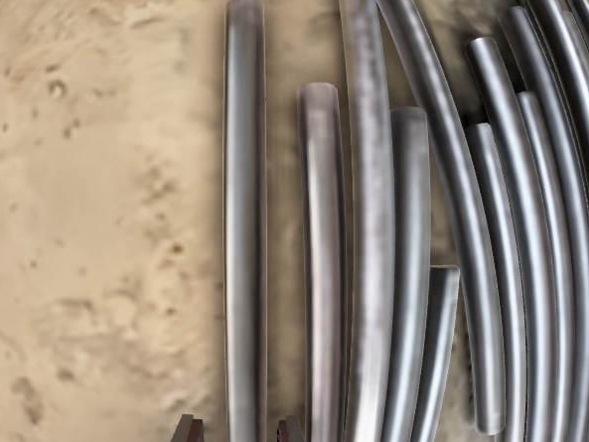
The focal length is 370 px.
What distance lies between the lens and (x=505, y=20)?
0.11m

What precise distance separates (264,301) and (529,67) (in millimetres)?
123

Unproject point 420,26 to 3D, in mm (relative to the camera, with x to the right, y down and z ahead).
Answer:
(43, -63, 105)

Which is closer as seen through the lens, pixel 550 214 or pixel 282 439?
pixel 282 439

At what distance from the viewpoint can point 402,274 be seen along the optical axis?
10.4 centimetres

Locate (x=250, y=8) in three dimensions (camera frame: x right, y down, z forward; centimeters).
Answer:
(-1.2, -6.3, 9.7)

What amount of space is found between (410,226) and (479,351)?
0.05 meters

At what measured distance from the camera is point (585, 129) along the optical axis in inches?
4.07

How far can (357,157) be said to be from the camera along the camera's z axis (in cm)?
10.4

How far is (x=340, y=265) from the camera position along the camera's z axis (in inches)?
3.99

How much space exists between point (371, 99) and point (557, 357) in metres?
0.12

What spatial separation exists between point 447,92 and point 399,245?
5.1 cm

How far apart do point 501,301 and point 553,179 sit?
47 mm

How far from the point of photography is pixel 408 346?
0.337 ft

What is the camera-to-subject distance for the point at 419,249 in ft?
0.34

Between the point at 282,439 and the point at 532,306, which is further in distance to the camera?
the point at 532,306

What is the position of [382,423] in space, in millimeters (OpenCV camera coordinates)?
(30, 65, 106)

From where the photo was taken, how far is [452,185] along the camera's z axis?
0.354 feet

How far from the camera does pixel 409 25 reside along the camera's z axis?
0.10 m

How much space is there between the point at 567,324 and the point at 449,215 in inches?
2.71

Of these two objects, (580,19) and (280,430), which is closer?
(280,430)
